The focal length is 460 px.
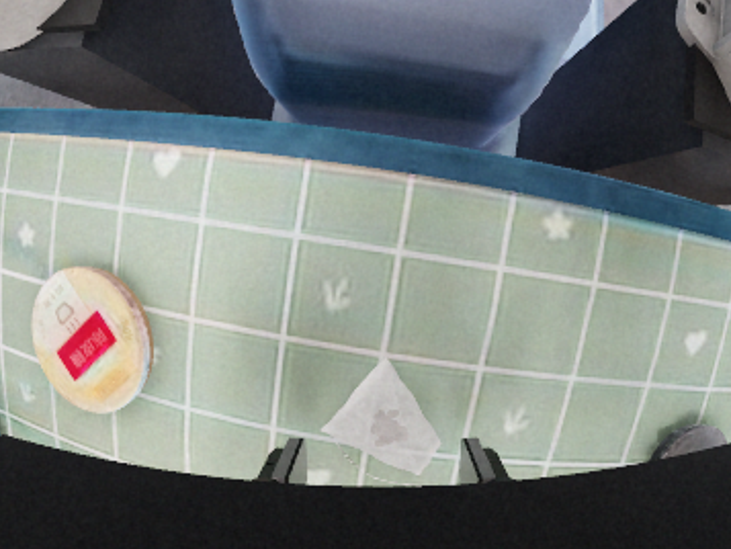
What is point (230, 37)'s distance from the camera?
0.417m

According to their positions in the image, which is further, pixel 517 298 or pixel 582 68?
pixel 582 68

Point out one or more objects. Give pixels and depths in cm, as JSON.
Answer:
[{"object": "round tin", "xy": [76, 326], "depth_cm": 20.9}, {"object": "tea bag", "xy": [406, 445], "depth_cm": 20.2}]

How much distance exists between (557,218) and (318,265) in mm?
117

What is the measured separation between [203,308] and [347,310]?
0.238 feet

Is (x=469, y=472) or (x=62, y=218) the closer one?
(x=469, y=472)

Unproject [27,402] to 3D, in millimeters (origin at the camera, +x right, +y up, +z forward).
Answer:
(-221, -85, 234)

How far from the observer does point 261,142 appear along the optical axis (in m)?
0.209

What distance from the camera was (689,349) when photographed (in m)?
0.209

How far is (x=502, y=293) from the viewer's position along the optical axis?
0.211 meters

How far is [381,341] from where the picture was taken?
21.6 cm

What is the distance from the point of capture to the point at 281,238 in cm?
21.3

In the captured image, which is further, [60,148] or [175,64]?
[175,64]

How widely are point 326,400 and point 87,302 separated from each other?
13.5 centimetres

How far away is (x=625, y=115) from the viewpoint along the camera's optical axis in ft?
0.965

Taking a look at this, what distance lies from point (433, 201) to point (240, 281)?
3.92 inches

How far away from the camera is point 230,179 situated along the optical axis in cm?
21.1

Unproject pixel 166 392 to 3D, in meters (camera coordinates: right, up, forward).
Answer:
(-0.107, -0.064, 0.226)
